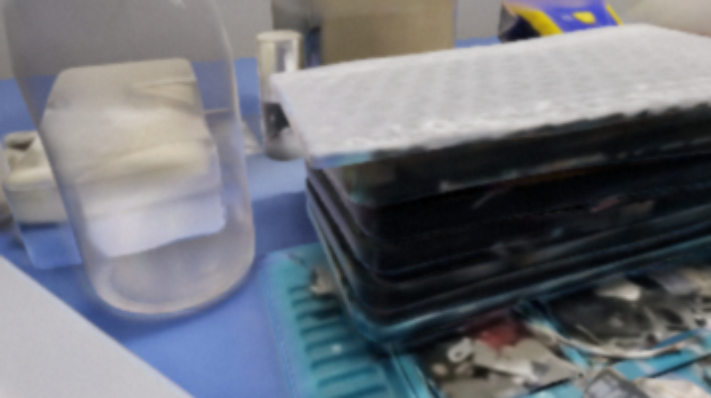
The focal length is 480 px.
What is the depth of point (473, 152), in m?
0.121
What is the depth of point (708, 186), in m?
0.159
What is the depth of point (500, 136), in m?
0.113
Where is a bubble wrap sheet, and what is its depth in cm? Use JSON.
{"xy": [482, 108], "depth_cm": 12.1}
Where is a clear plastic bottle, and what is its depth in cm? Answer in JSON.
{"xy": [110, 78], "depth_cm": 12.1}
